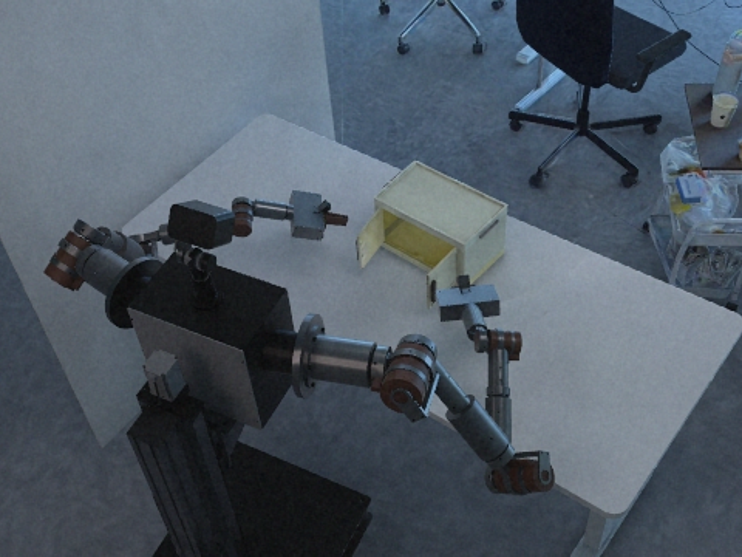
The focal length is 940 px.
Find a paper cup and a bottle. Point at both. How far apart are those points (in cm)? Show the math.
Paper cup: pixel (719, 119), depth ~ 303.9 cm
Bottle: pixel (733, 64), depth ~ 304.2 cm
Gap in the image plane ~ 18.7 cm
Depth gap = 304.2 - 303.9 = 0.3 cm
Distance = sqrt(gap in the image plane**2 + depth gap**2) = sqrt(18.7**2 + 0.3**2) = 18.7 cm
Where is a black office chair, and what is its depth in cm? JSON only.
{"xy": [592, 37], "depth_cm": 343.3}
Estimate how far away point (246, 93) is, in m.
3.16
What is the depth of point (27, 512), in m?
3.18
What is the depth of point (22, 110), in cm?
243.8
